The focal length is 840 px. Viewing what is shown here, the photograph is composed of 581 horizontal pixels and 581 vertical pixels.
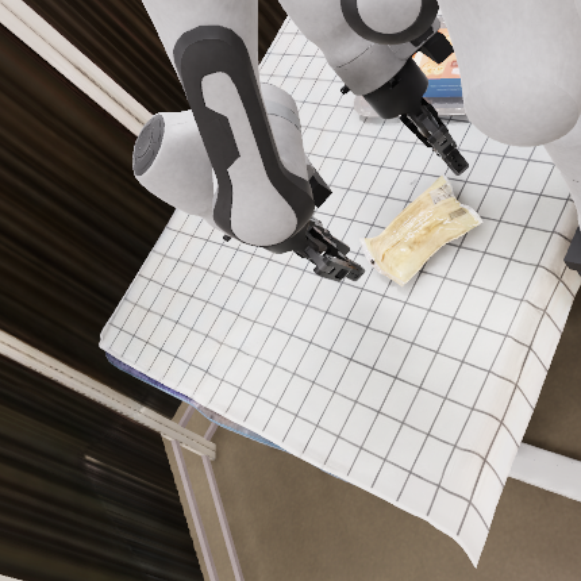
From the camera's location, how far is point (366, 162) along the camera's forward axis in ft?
4.147

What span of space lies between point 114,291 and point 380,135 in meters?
0.818

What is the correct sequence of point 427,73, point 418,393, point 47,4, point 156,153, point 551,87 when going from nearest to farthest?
1. point 551,87
2. point 156,153
3. point 418,393
4. point 427,73
5. point 47,4

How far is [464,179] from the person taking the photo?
1.140 m

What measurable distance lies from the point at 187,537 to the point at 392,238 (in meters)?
1.000

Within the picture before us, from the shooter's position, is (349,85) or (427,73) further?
(427,73)

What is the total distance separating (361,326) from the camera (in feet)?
3.698

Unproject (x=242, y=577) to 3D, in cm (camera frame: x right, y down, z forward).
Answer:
(-10.4, 63.2, 191.4)

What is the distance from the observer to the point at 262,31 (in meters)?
2.252

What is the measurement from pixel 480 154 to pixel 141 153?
0.494 meters

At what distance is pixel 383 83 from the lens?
3.152ft

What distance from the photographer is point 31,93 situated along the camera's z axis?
1616 millimetres

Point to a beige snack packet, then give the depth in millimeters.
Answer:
(403, 238), 1104 millimeters

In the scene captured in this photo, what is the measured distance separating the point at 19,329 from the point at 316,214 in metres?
0.767

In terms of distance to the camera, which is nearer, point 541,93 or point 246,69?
point 541,93

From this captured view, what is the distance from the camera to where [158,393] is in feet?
6.624

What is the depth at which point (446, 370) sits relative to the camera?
1021 millimetres

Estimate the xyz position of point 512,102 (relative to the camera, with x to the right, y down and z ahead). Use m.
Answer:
(0.175, -0.148, 0.649)
